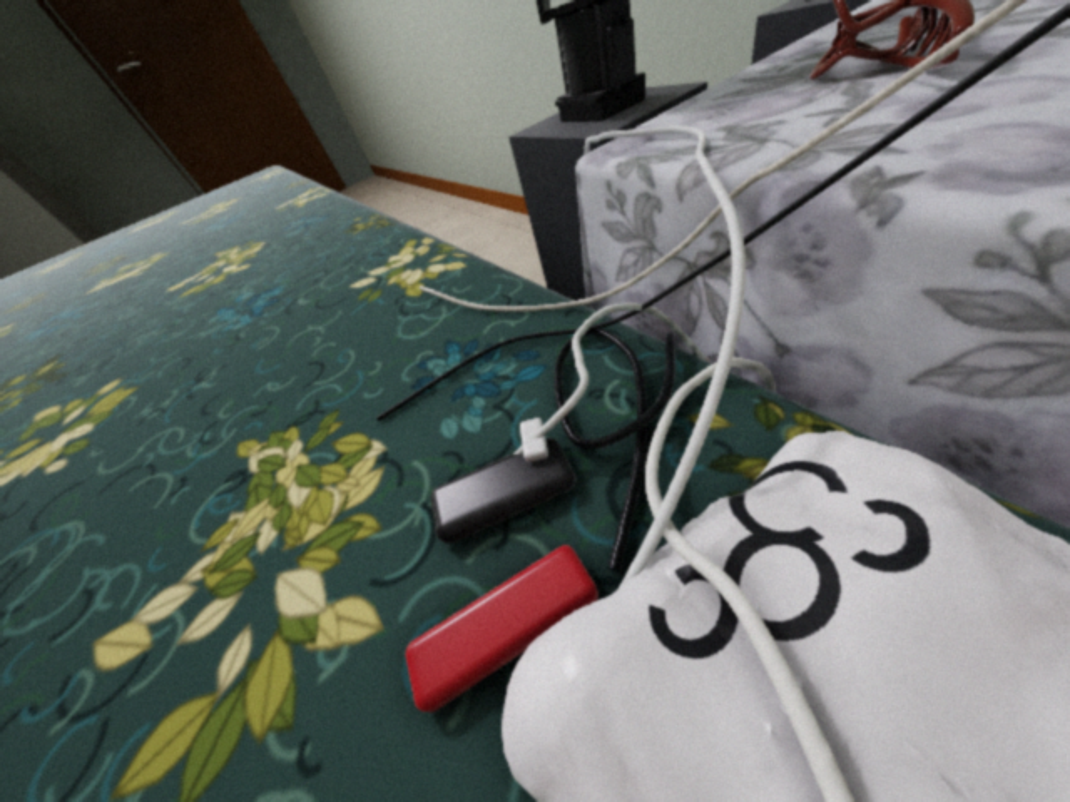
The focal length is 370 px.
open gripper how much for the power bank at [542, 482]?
27 mm
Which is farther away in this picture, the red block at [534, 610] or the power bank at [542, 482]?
The power bank
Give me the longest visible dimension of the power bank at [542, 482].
64 mm
